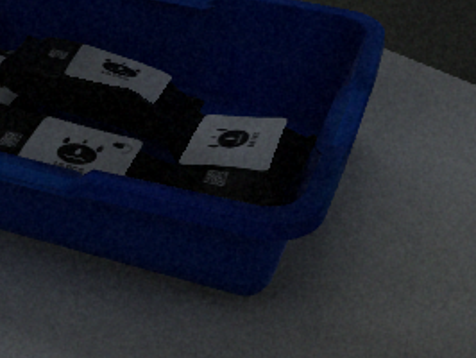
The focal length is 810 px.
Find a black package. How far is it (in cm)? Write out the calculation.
Position in the image: (81, 85)
Opposite edges: (7, 55), (189, 118)
Size in pixels = √((189 - 7)² + (118 - 55)²) = 193 px
Real size ≈ 12.9 cm
Distance = focal length · real size / size in pixels = 810 · 12.9 / 193 = 54.1 cm
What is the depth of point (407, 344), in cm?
42.1
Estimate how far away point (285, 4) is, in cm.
54.8
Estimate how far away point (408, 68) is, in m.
0.64
